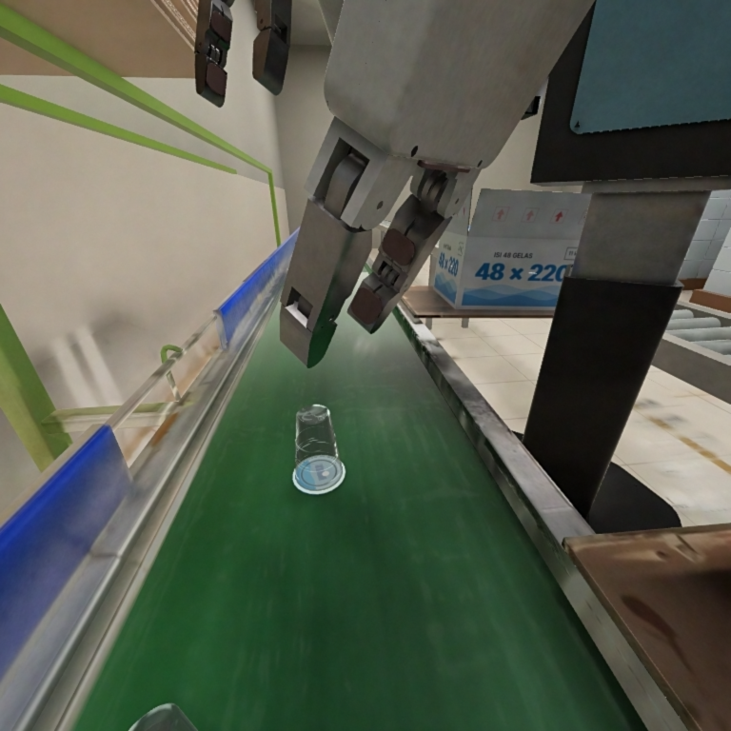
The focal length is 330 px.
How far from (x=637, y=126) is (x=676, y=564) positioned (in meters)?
0.46

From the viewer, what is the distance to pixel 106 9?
470mm

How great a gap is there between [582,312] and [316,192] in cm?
48.5

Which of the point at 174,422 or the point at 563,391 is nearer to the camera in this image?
the point at 174,422

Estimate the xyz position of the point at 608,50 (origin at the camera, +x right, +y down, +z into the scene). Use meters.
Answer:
(0.279, -0.362, 0.376)

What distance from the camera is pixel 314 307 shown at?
21.1 centimetres

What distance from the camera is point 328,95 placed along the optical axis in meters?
0.14

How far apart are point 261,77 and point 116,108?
1291 mm

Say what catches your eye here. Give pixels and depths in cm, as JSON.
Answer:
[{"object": "blue guard rail", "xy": [227, 310], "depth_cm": 66.3}, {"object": "brown board stand", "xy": [418, 302], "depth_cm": 87.3}, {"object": "clear water cup", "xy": [313, 476], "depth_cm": 36.3}]

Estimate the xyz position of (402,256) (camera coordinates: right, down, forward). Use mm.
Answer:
(31, -91, 274)

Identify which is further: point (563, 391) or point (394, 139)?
point (563, 391)

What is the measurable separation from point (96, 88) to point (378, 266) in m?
1.51

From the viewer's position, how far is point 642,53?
0.36 meters

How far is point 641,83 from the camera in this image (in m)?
0.37

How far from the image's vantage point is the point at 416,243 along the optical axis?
0.26 meters

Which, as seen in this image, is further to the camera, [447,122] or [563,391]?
[563,391]

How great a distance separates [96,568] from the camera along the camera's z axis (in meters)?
0.27

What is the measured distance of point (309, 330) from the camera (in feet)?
0.74
